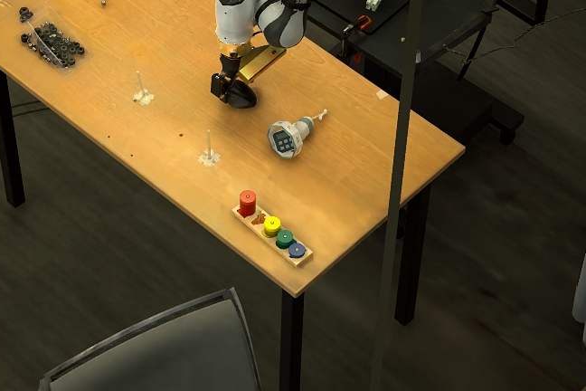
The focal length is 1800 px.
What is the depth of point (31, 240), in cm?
507.8
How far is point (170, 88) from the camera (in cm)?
444.2
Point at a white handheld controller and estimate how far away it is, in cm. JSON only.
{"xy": [287, 138], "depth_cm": 429.9}
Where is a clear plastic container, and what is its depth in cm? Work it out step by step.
Location: (54, 46)
Endpoints: (24, 11), (75, 69)
Span in pixels = sqrt((75 - 24)^2 + (69 - 11)^2) = 77 px
Actual span ≈ 19.3 cm
Depth = focal length * actual span / span in pixels = 1800 * 19.3 / 77 = 451.2 cm
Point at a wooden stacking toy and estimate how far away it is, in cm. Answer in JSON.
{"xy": [258, 222], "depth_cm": 416.7}
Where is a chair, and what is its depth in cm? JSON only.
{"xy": [184, 348], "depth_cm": 370.8}
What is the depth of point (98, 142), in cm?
433.9
